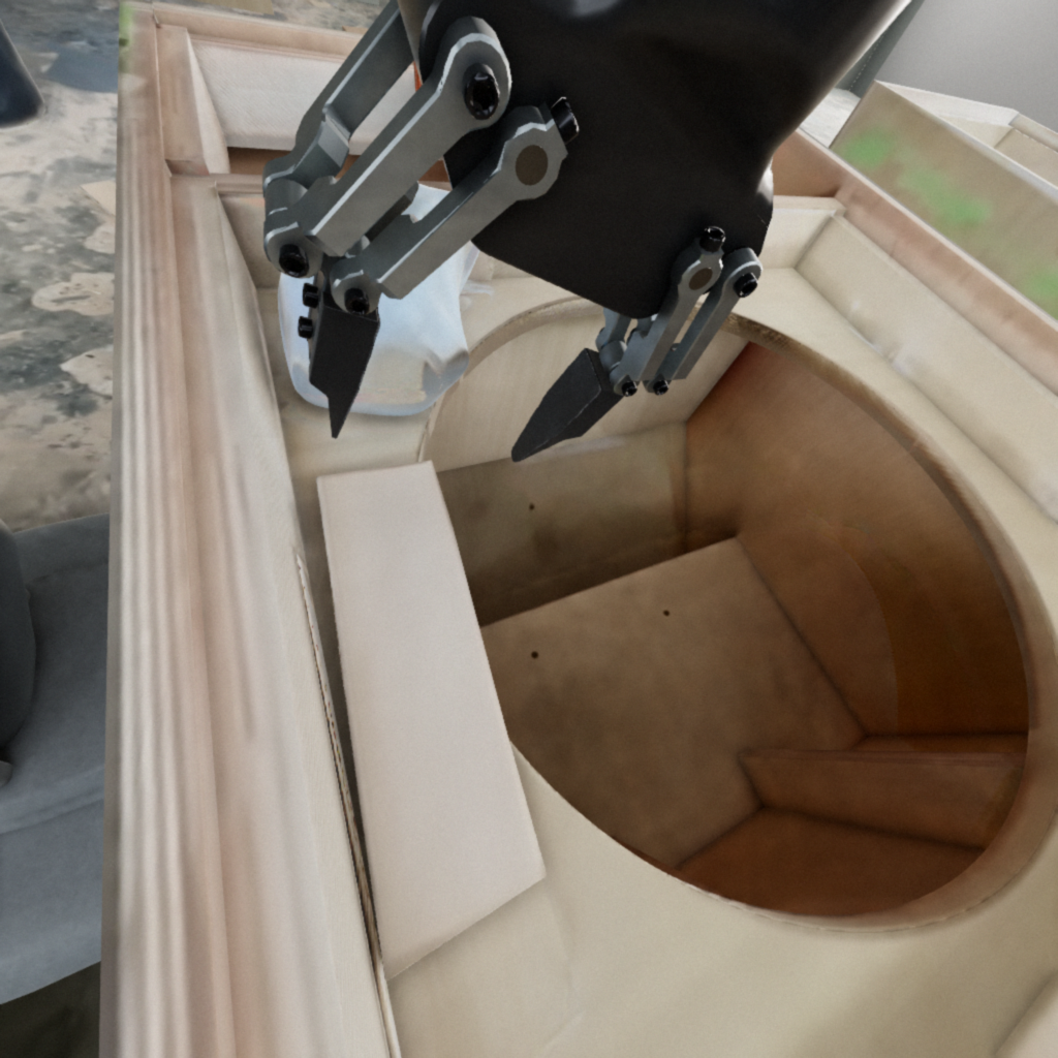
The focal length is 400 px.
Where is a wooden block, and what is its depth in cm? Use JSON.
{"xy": [427, 849], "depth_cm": 13.1}
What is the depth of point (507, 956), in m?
0.136
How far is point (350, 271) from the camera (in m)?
0.086
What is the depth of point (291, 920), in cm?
9.3
